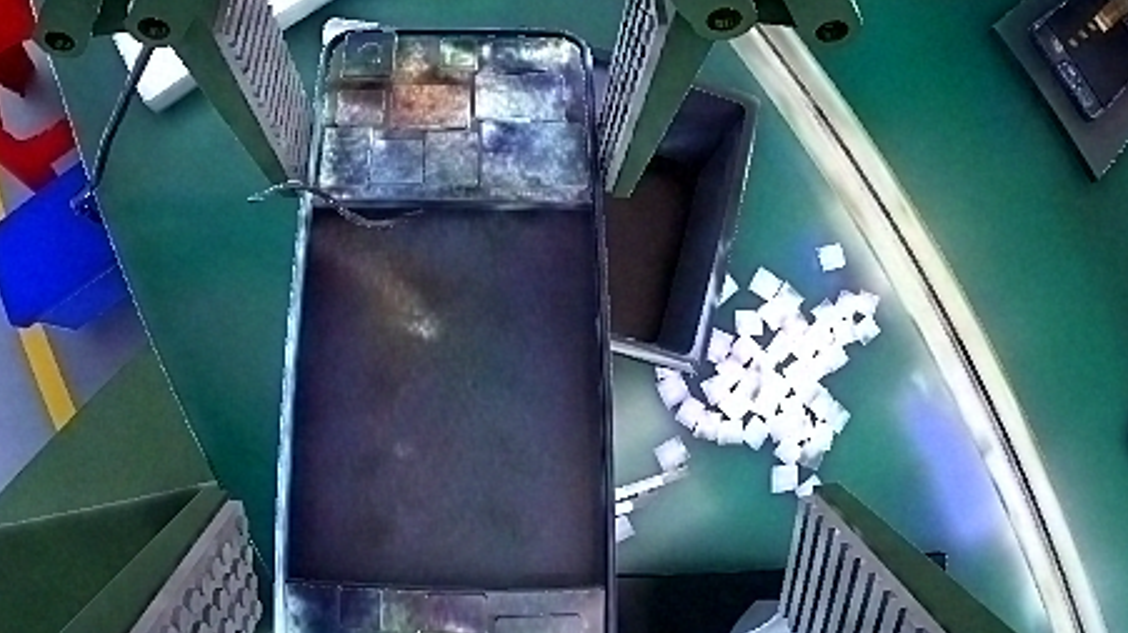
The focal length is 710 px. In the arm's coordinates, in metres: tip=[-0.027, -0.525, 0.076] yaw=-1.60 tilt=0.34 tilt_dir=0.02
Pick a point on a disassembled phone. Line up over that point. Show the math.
Disassembled phone: pixel (393, 303)
Going straight down, the gripper lands at: (518, 499)
Offset right in the image: about -0.029 m
Offset up in the image: about 0.044 m
Image right, in the arm's axes = (cos(yaw), sin(yaw)) = (cos(-1.60), sin(-1.60)) = (-0.029, -1.000)
Image up, in the arm's axes = (-sin(yaw), cos(yaw)) = (1.000, -0.029)
Move = offset right * image right + offset up * image up = -0.029 * (-0.029, -1.000) + 0.044 * (1.000, -0.029) = (0.045, 0.028) m
Target = tip + move = (-0.027, -0.525) + (0.045, 0.028) = (0.018, -0.497) m
Distance to move = sqrt(0.045^2 + 0.028^2) = 0.053 m
Lined up already (within 0.02 m)? 0.053 >= 0.02, so no
